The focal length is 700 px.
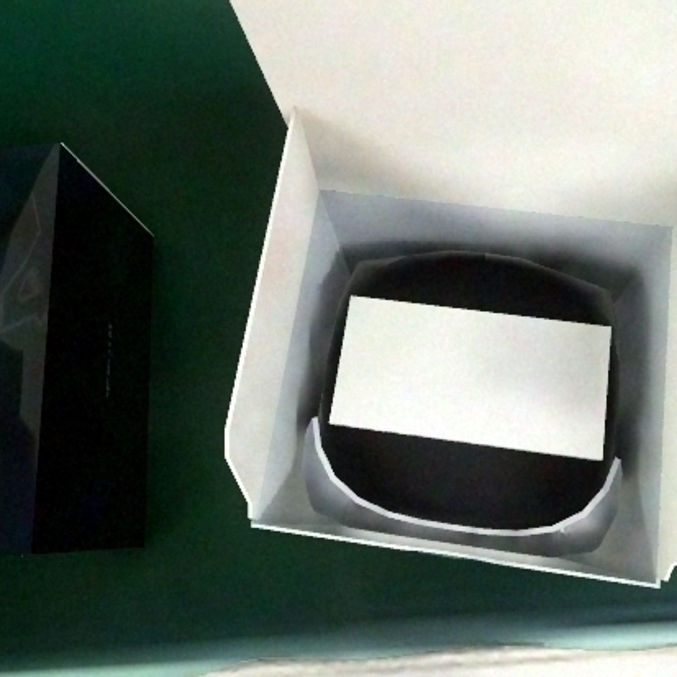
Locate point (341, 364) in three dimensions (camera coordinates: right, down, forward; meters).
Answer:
(0.001, 0.005, 0.138)

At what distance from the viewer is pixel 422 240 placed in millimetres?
160

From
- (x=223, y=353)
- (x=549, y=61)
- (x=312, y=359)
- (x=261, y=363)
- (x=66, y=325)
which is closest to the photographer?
(x=549, y=61)

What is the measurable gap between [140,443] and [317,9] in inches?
7.46

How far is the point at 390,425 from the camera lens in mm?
133

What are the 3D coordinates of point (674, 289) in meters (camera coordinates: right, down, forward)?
(0.063, -0.009, 0.124)

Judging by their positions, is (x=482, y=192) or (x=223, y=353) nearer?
(x=482, y=192)

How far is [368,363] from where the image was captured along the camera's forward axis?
0.137 metres

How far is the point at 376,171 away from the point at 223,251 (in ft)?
0.490

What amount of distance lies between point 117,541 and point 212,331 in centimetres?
7.9

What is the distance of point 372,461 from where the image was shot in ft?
0.442

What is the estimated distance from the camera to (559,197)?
127 millimetres

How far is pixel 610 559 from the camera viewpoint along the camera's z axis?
148mm

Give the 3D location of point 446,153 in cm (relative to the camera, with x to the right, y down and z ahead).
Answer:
(1.9, -3.2, 11.9)

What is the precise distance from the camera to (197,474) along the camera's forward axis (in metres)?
0.250

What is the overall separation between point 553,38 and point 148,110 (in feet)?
0.787

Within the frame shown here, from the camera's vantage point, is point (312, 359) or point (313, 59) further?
point (312, 359)

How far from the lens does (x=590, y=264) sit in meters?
0.155

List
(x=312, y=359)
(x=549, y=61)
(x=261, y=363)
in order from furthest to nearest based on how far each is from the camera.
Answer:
(x=312, y=359) → (x=261, y=363) → (x=549, y=61)

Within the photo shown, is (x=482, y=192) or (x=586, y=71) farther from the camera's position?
(x=482, y=192)

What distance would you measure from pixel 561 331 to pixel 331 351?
0.153 feet

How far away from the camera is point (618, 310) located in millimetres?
170

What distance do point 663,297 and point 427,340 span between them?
4.7 centimetres
